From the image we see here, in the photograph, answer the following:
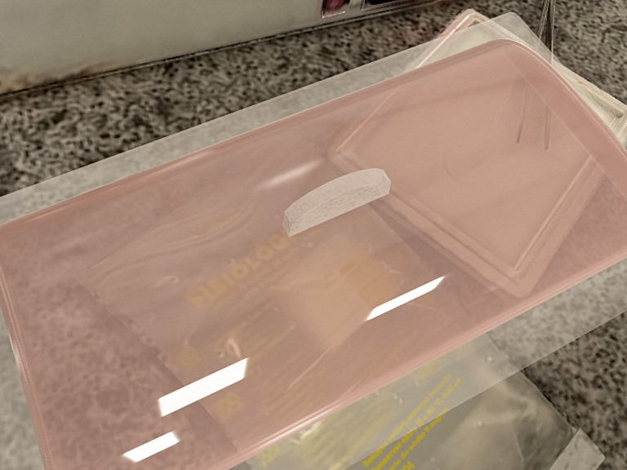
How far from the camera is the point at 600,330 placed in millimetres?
249

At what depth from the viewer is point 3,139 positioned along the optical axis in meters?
0.26

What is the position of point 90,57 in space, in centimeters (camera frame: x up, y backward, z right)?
(8.9, -26.2, -11.2)

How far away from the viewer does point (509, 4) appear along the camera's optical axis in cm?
33.3

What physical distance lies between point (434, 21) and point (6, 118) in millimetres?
248

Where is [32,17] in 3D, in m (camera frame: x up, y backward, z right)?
(0.096, -0.230, -0.125)

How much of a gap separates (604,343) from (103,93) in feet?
0.92

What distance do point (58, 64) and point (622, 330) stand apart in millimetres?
305

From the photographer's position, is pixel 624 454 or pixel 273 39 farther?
pixel 273 39

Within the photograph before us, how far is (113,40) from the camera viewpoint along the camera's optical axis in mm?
258

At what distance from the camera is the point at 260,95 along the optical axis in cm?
28.4

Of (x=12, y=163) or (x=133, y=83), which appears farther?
(x=133, y=83)

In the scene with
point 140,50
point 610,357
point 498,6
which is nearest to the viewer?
point 610,357

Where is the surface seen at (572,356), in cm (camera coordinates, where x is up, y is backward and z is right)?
(-5.7, -24.3, 12.1)

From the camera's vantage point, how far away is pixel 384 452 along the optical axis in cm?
20.4

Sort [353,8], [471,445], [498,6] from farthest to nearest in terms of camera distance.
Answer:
[498,6]
[353,8]
[471,445]

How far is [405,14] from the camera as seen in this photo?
1.051 feet

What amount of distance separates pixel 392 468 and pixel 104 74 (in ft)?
0.79

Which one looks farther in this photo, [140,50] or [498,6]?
[498,6]

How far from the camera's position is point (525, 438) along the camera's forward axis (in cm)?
21.4

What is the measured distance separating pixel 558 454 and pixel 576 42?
247mm

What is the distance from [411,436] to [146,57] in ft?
0.74

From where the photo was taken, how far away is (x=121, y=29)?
25.4 centimetres
